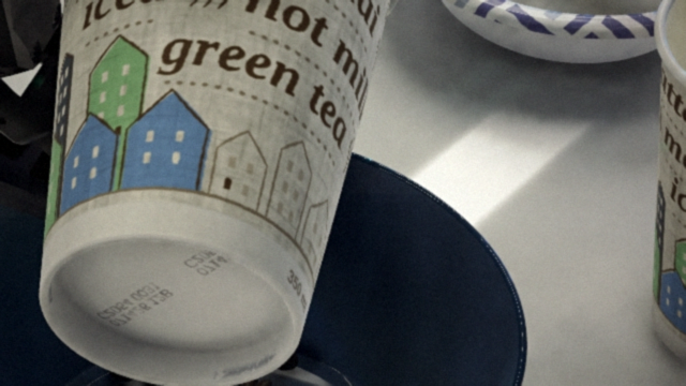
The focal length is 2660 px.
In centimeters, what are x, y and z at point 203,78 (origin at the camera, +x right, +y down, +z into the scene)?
(-3.1, -2.6, 59.4)

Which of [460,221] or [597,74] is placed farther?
[597,74]

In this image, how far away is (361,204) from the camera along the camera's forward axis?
0.815 m

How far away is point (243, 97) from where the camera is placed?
0.594 meters

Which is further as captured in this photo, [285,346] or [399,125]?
[399,125]

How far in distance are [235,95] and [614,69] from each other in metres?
0.397

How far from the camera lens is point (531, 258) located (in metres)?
0.886

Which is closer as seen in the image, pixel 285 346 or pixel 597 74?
pixel 285 346

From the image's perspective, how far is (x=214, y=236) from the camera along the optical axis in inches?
22.68

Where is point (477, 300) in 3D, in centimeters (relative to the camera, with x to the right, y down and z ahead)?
(4.0, 3.2, 78.4)

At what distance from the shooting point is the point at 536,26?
92.6cm

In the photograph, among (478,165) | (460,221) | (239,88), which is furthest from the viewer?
(478,165)

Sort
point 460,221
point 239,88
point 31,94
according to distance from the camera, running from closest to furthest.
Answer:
point 239,88 → point 31,94 → point 460,221

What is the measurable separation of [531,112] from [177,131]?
0.376m

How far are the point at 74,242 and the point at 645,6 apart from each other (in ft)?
1.500

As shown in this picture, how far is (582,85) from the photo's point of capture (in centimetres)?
96.2

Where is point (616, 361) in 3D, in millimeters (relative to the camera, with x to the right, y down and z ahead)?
(88, 54, 850)

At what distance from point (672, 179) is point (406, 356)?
0.320ft

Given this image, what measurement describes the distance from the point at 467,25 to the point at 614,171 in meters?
0.087

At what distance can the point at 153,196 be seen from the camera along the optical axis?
22.79 inches

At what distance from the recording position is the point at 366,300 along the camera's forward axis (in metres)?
0.820

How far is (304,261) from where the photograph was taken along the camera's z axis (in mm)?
595

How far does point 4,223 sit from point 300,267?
220 mm
